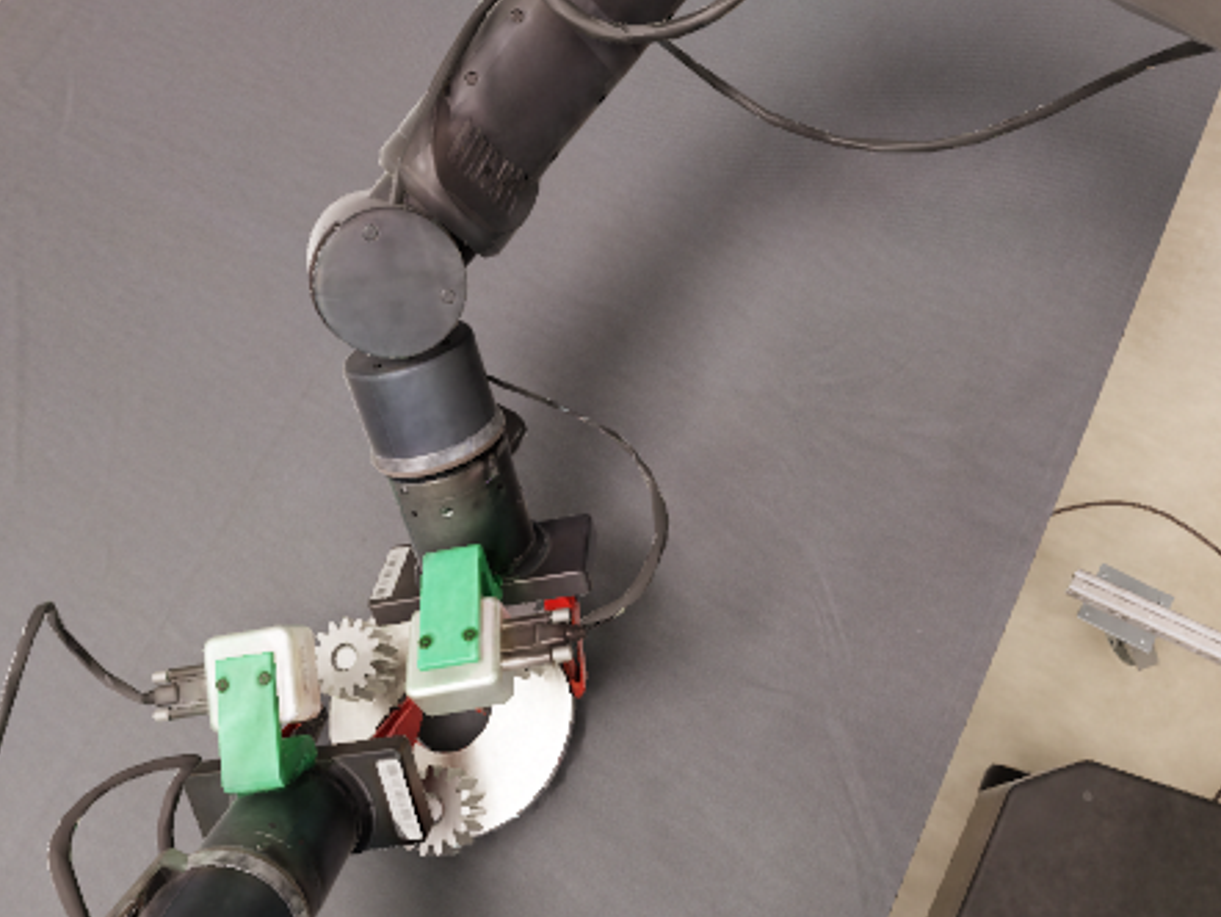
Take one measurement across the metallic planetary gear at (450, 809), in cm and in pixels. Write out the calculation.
True size ~ 4.2 cm
Edge pixels: (442, 856), (458, 768)
Apparent size = sqrt((458 - 442)**2 + (856 - 768)**2) = 89 px
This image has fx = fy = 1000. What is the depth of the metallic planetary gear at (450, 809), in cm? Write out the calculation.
Distance from the camera = focal length * true size / apparent size = 1000 * 4.2 / 89 = 47.2 cm
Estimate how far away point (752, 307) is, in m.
0.608
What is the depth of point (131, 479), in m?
0.645
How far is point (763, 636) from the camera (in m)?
0.540
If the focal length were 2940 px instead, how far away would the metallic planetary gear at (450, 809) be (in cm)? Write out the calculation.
Distance from the camera = focal length * true size / apparent size = 2940 * 4.2 / 89 = 138.7 cm
